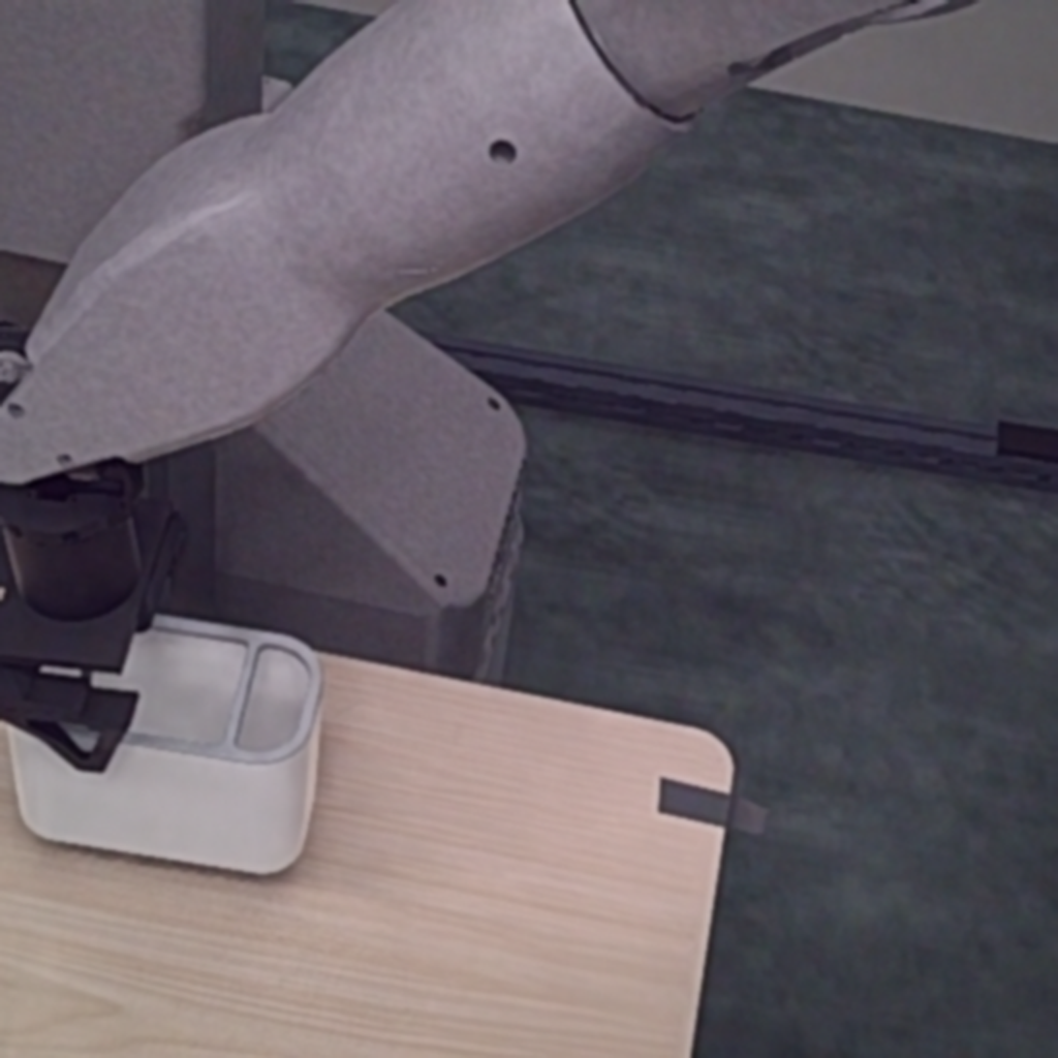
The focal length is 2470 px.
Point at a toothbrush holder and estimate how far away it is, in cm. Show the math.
Pixel: (232, 833)
Opposite edges: (20, 812), (315, 779)
Size in pixels = √((315 − 20)² + (812 − 779)²) = 297 px
Actual size ≈ 15.5 cm
Depth = focal length × actual size / size in pixels = 2470 × 15.5 / 297 = 128.9 cm
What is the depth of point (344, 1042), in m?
1.234
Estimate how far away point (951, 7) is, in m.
0.863
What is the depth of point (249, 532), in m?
1.761
